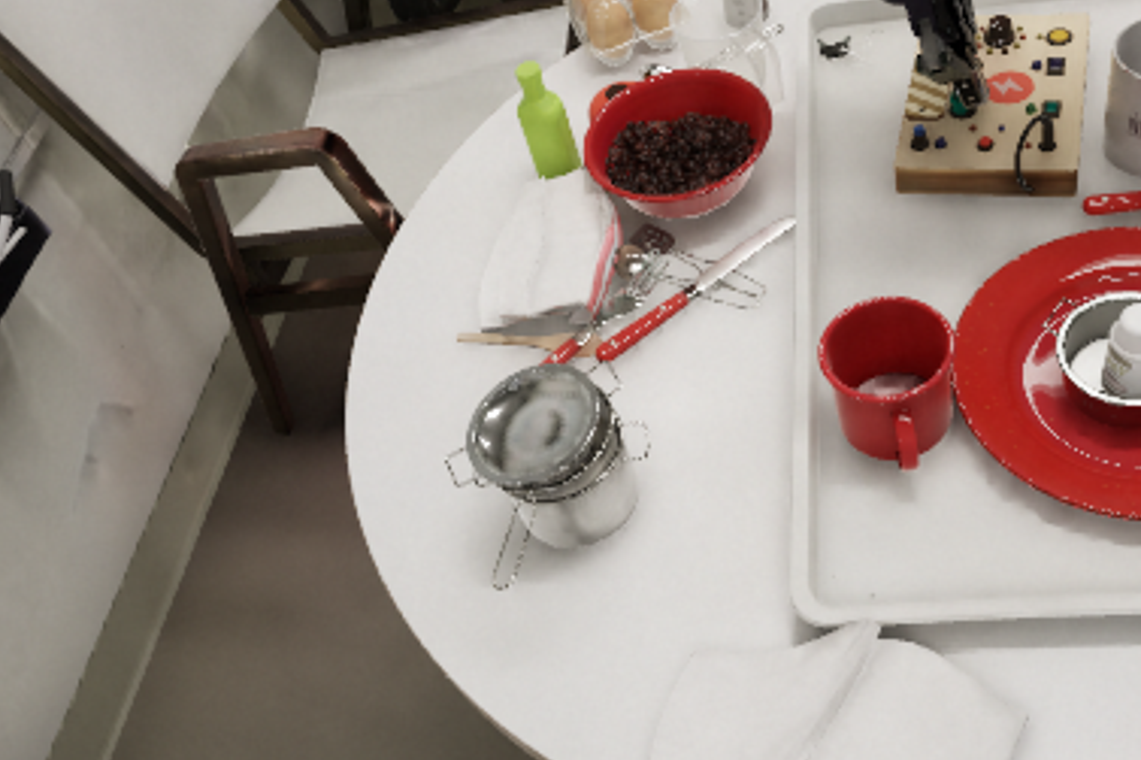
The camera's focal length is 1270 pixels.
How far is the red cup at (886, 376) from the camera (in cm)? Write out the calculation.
True size ≈ 11.3 cm
Opposite edges: (886, 297), (886, 460)
Size in pixels = 460 - 297 = 163 px
Depth = focal length * true size / size in pixels = 1270 * 11.3 / 163 = 88.0 cm
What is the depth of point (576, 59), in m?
1.251
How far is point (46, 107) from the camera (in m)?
1.546
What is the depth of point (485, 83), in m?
1.806
